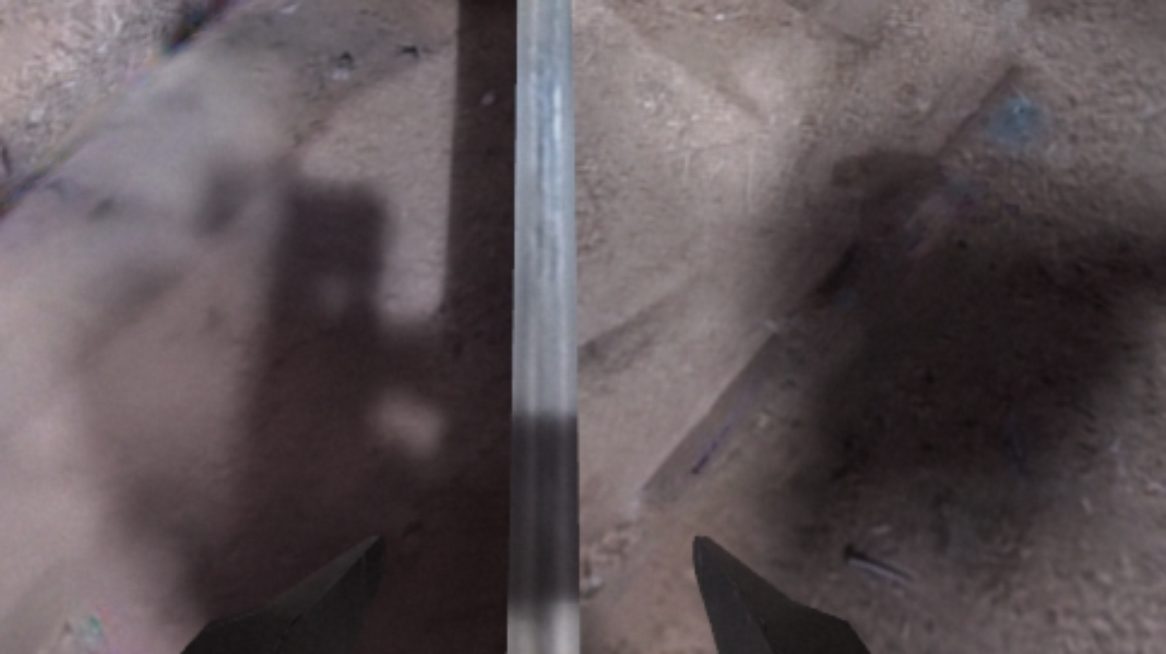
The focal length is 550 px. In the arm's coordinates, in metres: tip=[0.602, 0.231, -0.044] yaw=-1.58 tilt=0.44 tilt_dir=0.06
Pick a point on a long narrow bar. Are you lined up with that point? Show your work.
Long narrow bar: pixel (546, 414)
Going straight down, the gripper lands at: (544, 535)
Error right in the image: about 0.001 m
Error up in the image: about 0.028 m
Image right, in the arm's axes = (cos(yaw), sin(yaw)) = (cos(-1.58), sin(-1.58)) = (-0.009, -1.000)
Image up, in the arm's axes = (-sin(yaw), cos(yaw)) = (1.000, -0.009)
Move = error right * image right + error up * image up = 0.001 * (-0.009, -1.000) + 0.028 * (1.000, -0.009) = (0.028, -0.001) m
Target = tip + move = (0.602, 0.231) + (0.028, -0.001) = (0.630, 0.230) m
Length of the move = sqrt(0.028^2 + (-0.001)^2) = 0.028 m
Lined up (within 0.02 m)? 0.028 >= 0.02, so no
